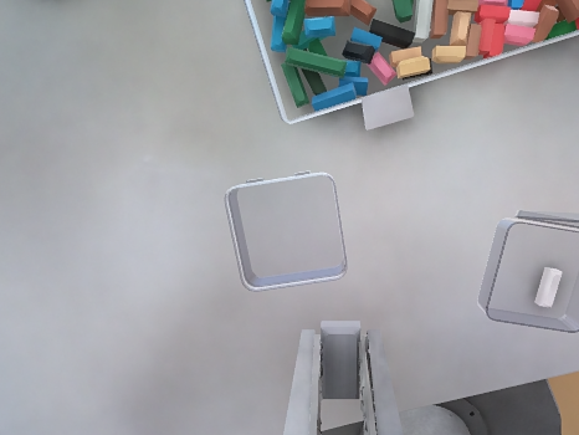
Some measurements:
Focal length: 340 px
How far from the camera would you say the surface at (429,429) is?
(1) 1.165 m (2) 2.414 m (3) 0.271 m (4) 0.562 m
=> 4
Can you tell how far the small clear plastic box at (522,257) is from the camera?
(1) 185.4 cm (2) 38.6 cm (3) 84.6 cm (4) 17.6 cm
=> 4
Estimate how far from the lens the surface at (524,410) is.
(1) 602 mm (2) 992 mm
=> 1
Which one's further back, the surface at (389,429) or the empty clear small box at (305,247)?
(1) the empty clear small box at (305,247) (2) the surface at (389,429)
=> 1
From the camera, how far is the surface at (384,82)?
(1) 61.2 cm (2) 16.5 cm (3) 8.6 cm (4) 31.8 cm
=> 2
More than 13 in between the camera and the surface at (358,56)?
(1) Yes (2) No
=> 2
